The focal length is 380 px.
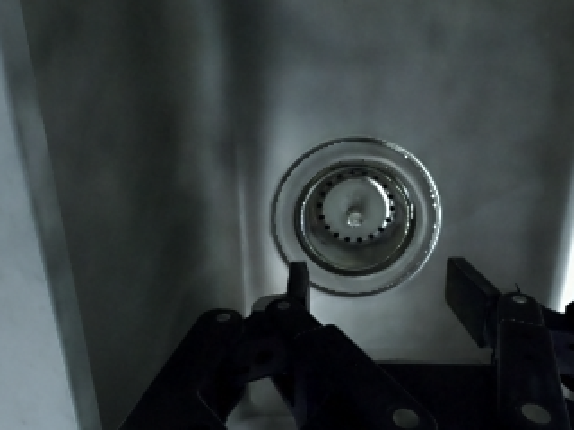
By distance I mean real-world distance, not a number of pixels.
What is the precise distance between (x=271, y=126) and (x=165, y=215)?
87 mm

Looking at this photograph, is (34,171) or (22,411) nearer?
(34,171)

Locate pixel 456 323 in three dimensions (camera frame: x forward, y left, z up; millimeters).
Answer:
(280, -129, -81)

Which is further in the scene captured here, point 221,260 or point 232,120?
point 221,260

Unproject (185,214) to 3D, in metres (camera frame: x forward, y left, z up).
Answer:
(0.250, 0.063, 0.001)

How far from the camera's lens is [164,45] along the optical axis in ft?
0.71

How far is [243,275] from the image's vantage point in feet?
0.93

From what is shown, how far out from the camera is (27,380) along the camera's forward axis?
13.5 cm

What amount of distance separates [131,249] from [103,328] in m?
0.04

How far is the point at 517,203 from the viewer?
9.78 inches

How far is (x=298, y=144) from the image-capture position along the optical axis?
252 mm

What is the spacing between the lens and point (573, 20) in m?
0.21

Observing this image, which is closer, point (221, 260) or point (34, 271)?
point (34, 271)

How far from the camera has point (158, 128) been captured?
0.21 metres

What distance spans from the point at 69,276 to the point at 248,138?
0.488 ft

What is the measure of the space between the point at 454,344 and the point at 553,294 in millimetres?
80

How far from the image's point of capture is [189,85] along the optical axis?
0.24 meters
